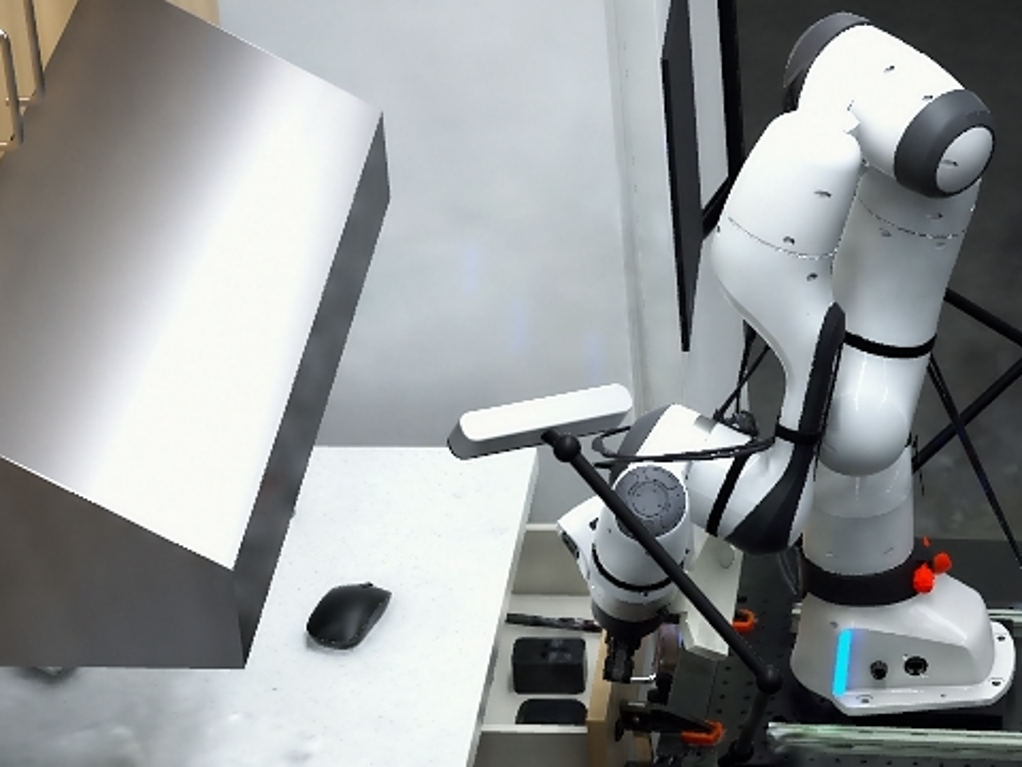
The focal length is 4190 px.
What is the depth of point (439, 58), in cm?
436.9
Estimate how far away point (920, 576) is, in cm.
411.2
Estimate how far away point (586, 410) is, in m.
3.804
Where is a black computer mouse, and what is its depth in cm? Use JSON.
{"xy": [350, 614], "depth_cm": 420.8}
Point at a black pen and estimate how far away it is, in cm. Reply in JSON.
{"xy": [537, 623], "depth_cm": 449.5}
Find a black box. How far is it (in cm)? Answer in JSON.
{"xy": [548, 672], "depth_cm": 437.6}
